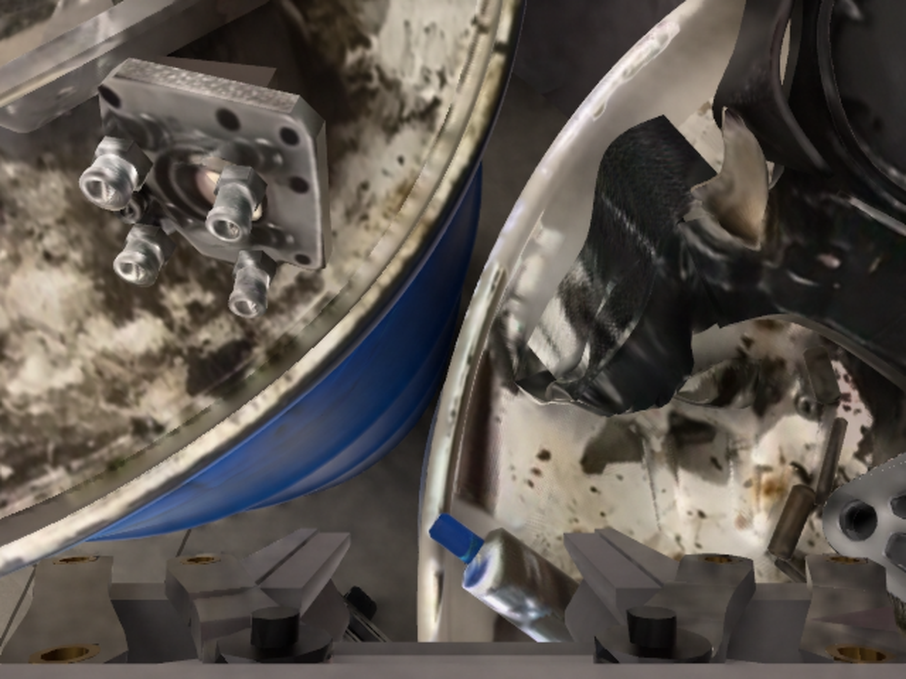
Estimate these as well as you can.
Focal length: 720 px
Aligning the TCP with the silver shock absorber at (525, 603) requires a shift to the right.
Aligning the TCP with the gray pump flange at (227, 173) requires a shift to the left.
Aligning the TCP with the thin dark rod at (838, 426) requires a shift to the right.
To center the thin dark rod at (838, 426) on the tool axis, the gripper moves 15.1 cm to the right and 3.4 cm up.
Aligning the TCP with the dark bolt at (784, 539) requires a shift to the right.
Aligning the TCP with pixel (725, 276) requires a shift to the right.
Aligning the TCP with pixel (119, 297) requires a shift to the left.
